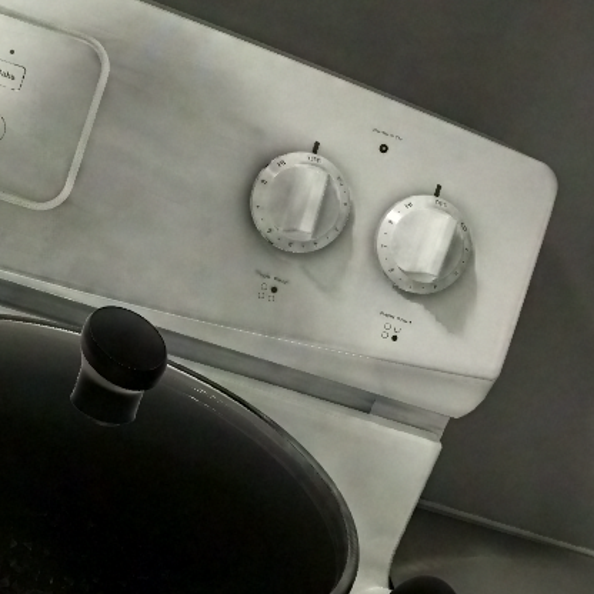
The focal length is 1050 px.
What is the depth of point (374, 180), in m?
0.574
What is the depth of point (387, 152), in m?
0.575
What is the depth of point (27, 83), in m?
0.548
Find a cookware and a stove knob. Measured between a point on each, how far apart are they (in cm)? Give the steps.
Cookware: pixel (139, 497), depth ≈ 36.9 cm
Stove knob: pixel (421, 244), depth ≈ 55.9 cm
Difference in the image plane ≈ 16.6 cm
Depth difference = 55.9 - 36.9 = 19.0 cm
Straight-line distance = √(difference in the image plane² + depth difference²) = √(16.6² + 19.0²) = 25.2 cm
